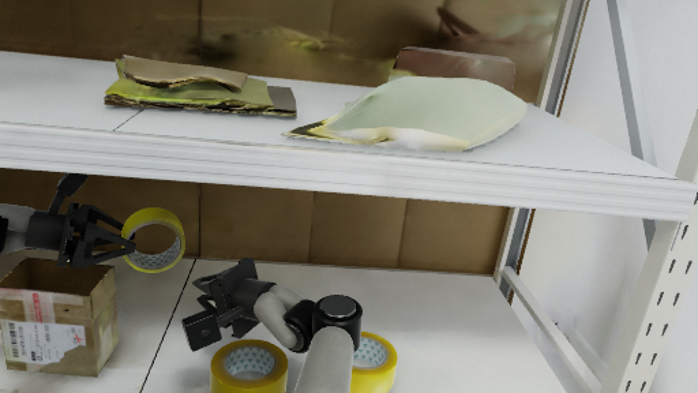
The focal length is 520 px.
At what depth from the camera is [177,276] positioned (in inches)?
43.90

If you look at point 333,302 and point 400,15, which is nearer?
point 333,302

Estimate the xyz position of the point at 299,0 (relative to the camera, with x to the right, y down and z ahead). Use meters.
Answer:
(-0.099, -0.388, 1.039)

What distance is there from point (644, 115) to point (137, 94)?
0.74 metres

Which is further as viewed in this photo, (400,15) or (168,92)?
(400,15)

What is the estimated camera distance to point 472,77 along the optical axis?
97.1 centimetres

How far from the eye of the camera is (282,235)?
1.22m

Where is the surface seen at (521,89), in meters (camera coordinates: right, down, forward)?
(0.378, -0.234, 1.147)

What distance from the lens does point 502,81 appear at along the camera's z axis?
961 millimetres

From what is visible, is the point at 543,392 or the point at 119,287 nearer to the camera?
the point at 543,392

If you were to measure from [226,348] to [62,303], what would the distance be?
0.824ft

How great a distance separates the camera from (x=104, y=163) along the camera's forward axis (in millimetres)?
590

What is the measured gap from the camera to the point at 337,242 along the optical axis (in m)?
1.25

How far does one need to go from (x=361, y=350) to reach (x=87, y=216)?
1.641ft

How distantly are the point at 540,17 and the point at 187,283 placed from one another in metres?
0.92

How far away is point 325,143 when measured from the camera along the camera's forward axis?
63.7 centimetres

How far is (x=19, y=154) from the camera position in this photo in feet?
1.90
